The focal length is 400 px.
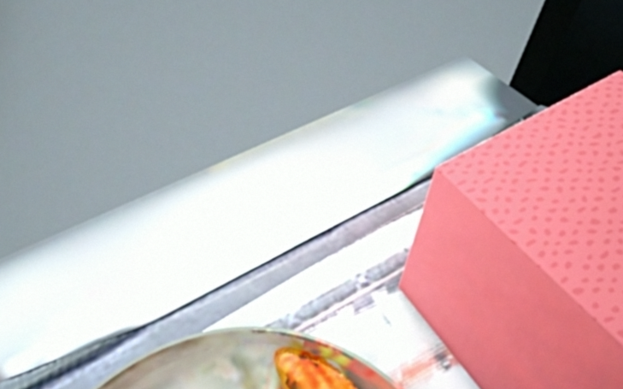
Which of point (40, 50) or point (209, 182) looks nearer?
point (40, 50)

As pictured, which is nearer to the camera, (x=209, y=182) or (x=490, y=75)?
(x=209, y=182)

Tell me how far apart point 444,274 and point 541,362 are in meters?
0.050

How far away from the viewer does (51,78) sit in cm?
22.4

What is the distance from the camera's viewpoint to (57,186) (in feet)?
0.869

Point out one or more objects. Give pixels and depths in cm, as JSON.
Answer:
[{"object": "pink cube", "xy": [543, 244], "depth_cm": 12.7}]

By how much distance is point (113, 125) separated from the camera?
0.259 meters

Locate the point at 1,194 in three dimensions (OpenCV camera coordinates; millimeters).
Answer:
(-191, 2, 248)

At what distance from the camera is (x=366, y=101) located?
0.364 meters

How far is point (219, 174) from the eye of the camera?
1.040 feet

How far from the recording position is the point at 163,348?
0.180 metres

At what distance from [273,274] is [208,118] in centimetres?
12.0

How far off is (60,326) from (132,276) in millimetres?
51

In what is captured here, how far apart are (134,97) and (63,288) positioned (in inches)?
5.23

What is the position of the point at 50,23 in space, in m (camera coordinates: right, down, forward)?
(-0.128, -0.081, 0.209)

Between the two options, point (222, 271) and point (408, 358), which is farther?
point (222, 271)

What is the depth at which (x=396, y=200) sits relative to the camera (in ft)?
0.951

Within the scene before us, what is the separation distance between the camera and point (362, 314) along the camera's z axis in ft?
0.708
